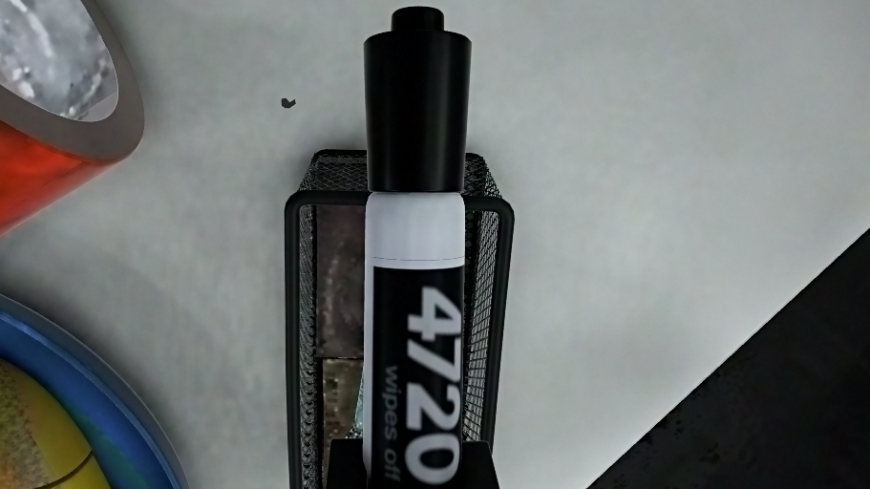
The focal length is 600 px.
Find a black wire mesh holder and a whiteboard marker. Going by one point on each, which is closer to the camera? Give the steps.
Black wire mesh holder: pixel (292, 297), depth ≈ 16.1 cm
Whiteboard marker: pixel (428, 327), depth ≈ 9.6 cm
Compare the depths: 9.6 < 16.1
Closer to the camera: whiteboard marker
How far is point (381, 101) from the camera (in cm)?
9.4
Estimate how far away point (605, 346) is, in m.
0.233
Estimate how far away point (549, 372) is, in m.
0.237
